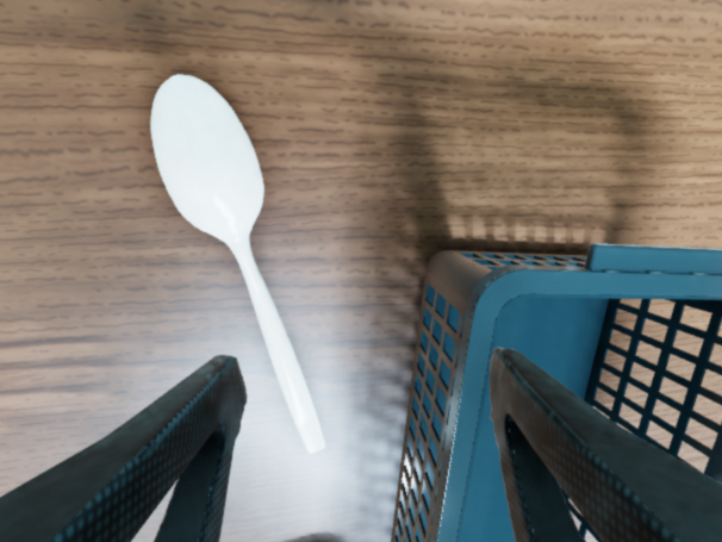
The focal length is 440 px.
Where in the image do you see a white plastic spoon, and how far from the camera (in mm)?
(204, 176), 159 mm

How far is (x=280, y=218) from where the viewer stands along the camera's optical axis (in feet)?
0.595

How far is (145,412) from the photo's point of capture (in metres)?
0.073

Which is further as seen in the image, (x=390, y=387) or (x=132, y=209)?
(x=390, y=387)

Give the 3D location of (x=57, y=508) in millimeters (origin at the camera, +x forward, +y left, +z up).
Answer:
(51, 34, -27)

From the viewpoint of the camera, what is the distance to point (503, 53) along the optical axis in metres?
0.179

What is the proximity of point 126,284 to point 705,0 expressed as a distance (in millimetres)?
271

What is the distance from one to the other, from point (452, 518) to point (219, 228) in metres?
0.130

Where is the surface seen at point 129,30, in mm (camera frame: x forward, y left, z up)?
(153, 80, 83)

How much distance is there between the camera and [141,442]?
64 millimetres

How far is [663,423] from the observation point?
196mm

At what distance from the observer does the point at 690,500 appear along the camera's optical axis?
0.160ft

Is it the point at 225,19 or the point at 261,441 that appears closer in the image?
the point at 225,19

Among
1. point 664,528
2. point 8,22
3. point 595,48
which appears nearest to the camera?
point 664,528

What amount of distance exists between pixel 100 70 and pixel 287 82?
0.064m

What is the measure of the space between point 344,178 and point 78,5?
0.106 m

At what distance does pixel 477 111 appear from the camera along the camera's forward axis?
0.603ft

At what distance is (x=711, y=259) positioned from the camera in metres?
0.133
